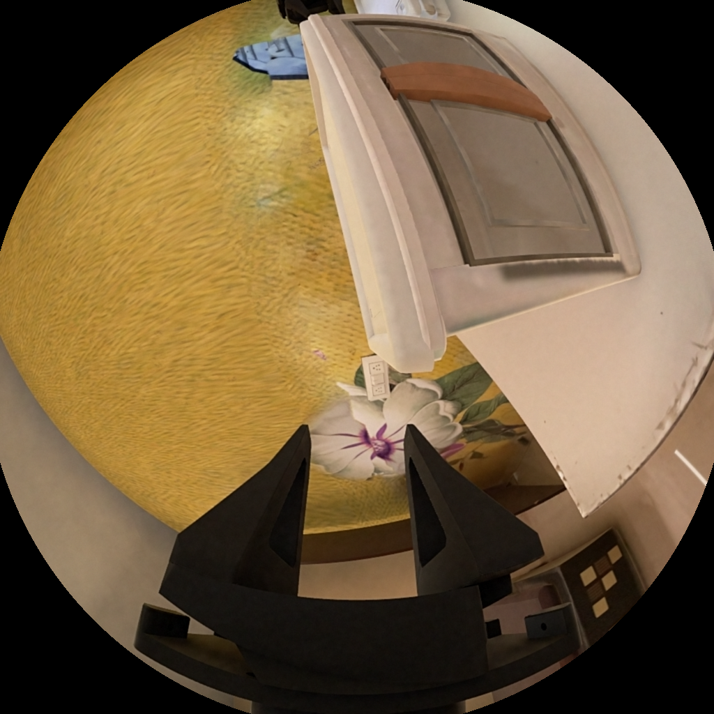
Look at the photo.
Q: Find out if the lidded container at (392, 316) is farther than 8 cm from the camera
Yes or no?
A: Yes.
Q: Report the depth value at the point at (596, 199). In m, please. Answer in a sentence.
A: The range from the camera to the point at (596, 199) is 0.127 m.
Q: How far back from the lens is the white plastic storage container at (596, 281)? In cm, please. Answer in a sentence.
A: The white plastic storage container at (596, 281) lies at roughly 13.7 cm from the camera.
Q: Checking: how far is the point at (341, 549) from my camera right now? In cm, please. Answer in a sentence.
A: Along the camera's viewing axis, the point at (341, 549) is 114.6 cm out.
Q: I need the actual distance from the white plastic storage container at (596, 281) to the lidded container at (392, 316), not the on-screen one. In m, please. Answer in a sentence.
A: The vector from the white plastic storage container at (596, 281) to the lidded container at (392, 316) has a length of 0.178 m.
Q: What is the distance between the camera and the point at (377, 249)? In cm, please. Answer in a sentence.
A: In this image, the depth of the point at (377, 249) is roughly 13.6 cm.
